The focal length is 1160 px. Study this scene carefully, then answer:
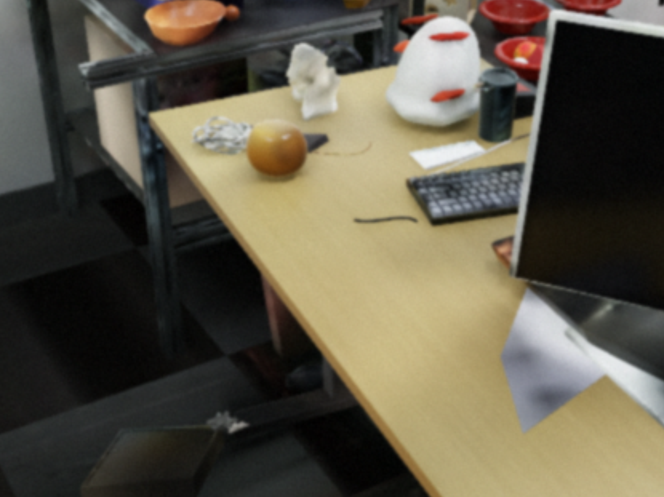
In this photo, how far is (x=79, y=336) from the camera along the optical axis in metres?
3.02

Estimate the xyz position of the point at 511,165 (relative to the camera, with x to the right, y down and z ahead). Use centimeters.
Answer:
(33.3, -15.5, 214.6)

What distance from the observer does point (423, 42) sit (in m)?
2.26

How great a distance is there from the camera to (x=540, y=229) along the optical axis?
1713 millimetres

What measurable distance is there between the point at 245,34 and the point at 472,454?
138.3 centimetres

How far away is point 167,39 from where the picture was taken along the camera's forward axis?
2.54 m

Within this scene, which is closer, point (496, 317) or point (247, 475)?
point (496, 317)

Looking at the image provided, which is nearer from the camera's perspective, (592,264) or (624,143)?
(624,143)

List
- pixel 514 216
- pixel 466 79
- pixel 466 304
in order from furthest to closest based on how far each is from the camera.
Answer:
pixel 466 79, pixel 514 216, pixel 466 304

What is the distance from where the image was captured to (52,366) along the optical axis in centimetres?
291.8

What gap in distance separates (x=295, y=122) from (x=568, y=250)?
818mm

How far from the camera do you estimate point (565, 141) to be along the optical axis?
1623 millimetres

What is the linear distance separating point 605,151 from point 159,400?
1.52m

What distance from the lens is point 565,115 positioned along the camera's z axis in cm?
160.4

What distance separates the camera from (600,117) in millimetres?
1577

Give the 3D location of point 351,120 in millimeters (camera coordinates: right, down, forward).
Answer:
(39, -259, 2358)

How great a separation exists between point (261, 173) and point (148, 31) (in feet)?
2.15
